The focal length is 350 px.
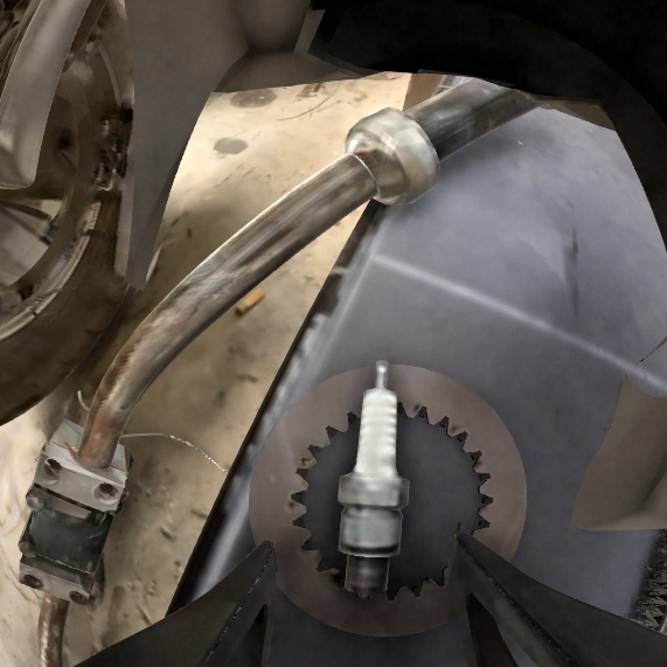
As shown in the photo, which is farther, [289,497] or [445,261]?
[445,261]

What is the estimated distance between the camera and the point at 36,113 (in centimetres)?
11.3

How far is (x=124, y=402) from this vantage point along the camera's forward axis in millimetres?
148

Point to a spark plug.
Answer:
(372, 529)

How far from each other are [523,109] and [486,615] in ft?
0.691

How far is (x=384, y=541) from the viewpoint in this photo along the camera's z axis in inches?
3.46

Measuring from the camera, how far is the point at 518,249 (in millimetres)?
152

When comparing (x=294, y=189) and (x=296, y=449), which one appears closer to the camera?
(x=296, y=449)

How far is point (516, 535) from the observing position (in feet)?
0.322

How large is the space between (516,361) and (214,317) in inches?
4.85

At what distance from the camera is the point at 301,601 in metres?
0.091

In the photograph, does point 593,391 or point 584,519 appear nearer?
point 584,519

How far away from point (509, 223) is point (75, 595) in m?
0.362

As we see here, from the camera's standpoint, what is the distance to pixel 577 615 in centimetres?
3.7

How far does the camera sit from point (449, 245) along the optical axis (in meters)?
0.151

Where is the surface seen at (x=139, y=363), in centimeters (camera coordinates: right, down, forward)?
(-8.4, 1.3, 13.8)

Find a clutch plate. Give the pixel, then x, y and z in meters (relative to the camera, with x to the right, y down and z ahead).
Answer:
(270,480), at (-0.021, 0.048, 0.108)

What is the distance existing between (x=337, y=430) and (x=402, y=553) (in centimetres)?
4.8

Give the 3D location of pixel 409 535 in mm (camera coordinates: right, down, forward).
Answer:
(25, 67, 102)
